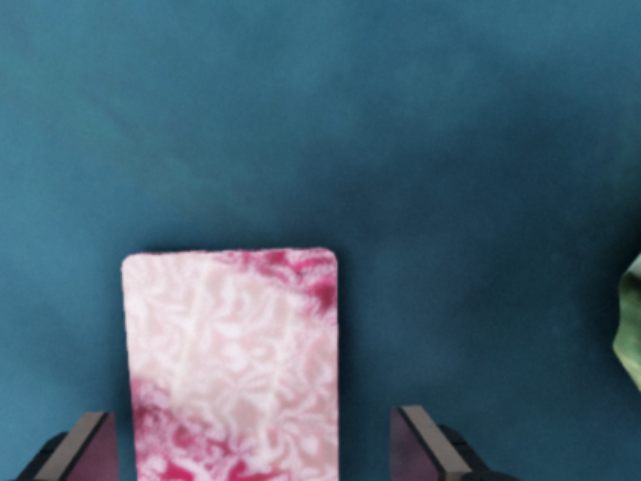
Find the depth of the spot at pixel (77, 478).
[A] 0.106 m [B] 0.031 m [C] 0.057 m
[A]
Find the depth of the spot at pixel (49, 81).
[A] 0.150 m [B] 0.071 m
[A]
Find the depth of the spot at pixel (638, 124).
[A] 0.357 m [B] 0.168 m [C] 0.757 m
[B]
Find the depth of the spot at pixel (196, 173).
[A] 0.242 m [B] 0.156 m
[B]
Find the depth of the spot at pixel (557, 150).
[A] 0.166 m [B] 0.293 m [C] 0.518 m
[A]
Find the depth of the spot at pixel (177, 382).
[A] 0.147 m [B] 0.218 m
[A]
